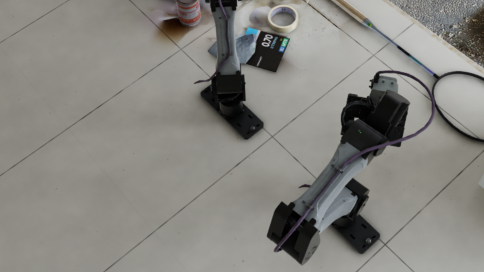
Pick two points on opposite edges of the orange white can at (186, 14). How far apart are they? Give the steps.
Physical size ≈ 6.7 cm
Opposite edges: (178, 16), (200, 13)
Size in pixels = sqrt((200 - 178)^2 + (16 - 13)^2) = 22 px
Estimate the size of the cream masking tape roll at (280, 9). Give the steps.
Physical size ≈ 9.0 cm
Opposite edges: (268, 18), (298, 18)
Size in pixels = 298 - 268 = 30 px
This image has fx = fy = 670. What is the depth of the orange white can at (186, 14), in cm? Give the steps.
Distance = focal length * physical size / size in pixels = 670 * 6.7 / 22 = 204.0 cm
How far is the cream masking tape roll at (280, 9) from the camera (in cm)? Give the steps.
Distance = focal length * physical size / size in pixels = 670 * 9.0 / 30 = 201.0 cm
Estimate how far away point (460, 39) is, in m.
2.34
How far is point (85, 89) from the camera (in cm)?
194.1
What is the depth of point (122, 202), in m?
1.73
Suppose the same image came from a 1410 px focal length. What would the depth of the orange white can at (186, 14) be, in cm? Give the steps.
Distance = focal length * physical size / size in pixels = 1410 * 6.7 / 22 = 429.4 cm
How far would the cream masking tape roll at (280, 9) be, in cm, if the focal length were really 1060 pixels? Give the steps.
Distance = focal length * physical size / size in pixels = 1060 * 9.0 / 30 = 318.0 cm
